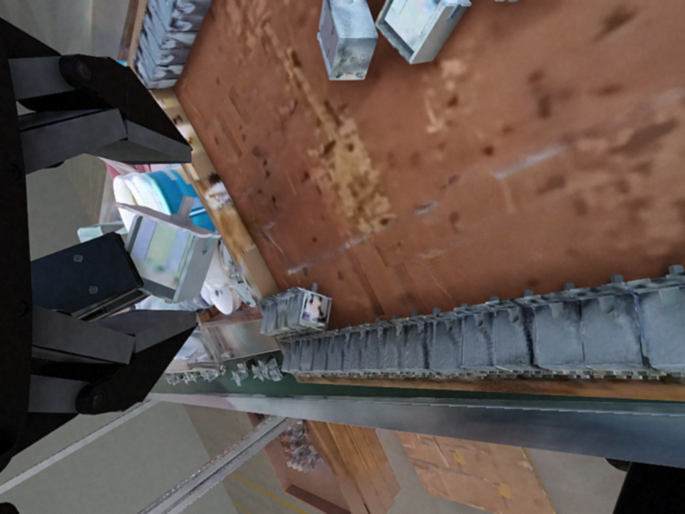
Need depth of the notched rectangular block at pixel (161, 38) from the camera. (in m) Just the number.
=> 0.346
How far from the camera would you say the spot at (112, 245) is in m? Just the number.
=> 0.169
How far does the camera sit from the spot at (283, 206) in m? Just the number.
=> 0.374
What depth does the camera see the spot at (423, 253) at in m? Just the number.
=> 0.273
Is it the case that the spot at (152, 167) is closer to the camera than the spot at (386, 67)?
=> No.
